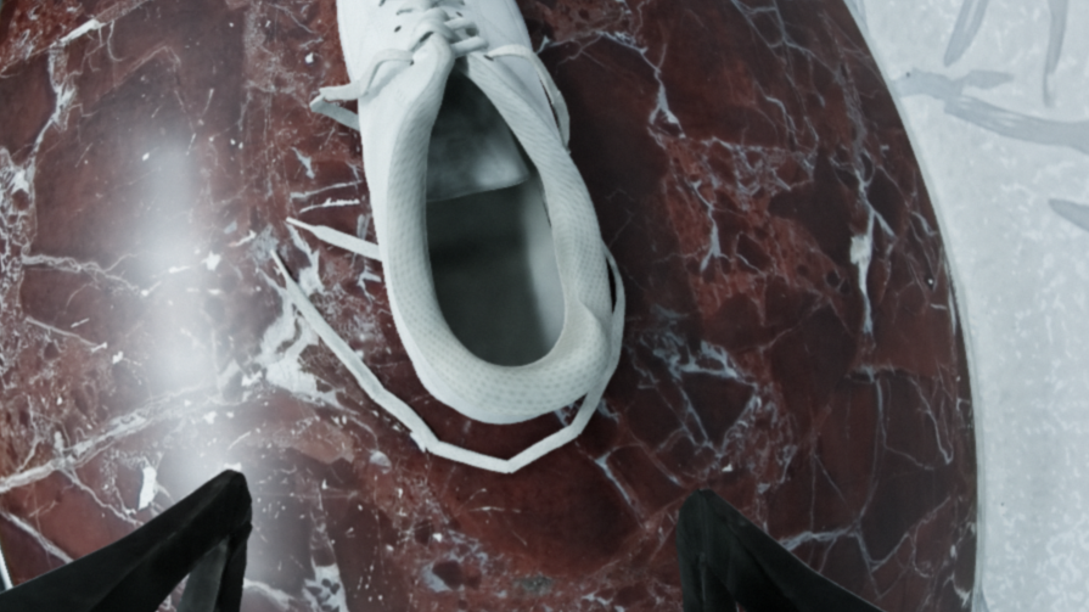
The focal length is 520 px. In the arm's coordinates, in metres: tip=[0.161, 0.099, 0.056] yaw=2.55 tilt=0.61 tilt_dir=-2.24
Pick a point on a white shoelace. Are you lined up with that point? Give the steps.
White shoelace: at (314, 319)
Where the gripper would land, going straight down: (454, 425)
Gap right in the image ≈ -0.071 m
Gap up in the image ≈ 0.048 m
Image right, in the arm's axes = (cos(yaw), sin(yaw)) = (cos(2.55), sin(2.55)) = (-0.830, 0.558)
Image up, in the arm's axes = (-sin(yaw), cos(yaw)) = (-0.558, -0.830)
Move = gap right · image right + gap up · image up = -0.071 · (-0.830, 0.558) + 0.048 · (-0.558, -0.830) = (0.032, -0.079) m
Goal = tip + move = (0.161, 0.099) + (0.032, -0.079) = (0.193, 0.020) m
Length of the move = √(0.032² + (-0.079)²) = 0.085 m
Lined up (within 0.02 m)? 0.085 ≥ 0.02, so no
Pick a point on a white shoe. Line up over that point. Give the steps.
White shoe: at (476, 183)
Where the gripper would land, going straight down: (454, 425)
Gap right in the image ≈ 0.004 m
Gap up in the image ≈ 0.097 m
Image right, in the arm's axes = (cos(yaw), sin(yaw)) = (cos(2.55), sin(2.55)) = (-0.830, 0.558)
Image up, in the arm's axes = (-sin(yaw), cos(yaw)) = (-0.558, -0.830)
Move = gap right · image right + gap up · image up = 0.004 · (-0.830, 0.558) + 0.097 · (-0.558, -0.830) = (-0.057, -0.078) m
Goal = tip + move = (0.161, 0.099) + (-0.057, -0.078) = (0.104, 0.021) m
Length of the move = √((-0.057)² + (-0.078)²) = 0.097 m
Lined up to begin with (within 0.02 m)? 0.097 ≥ 0.02, so no
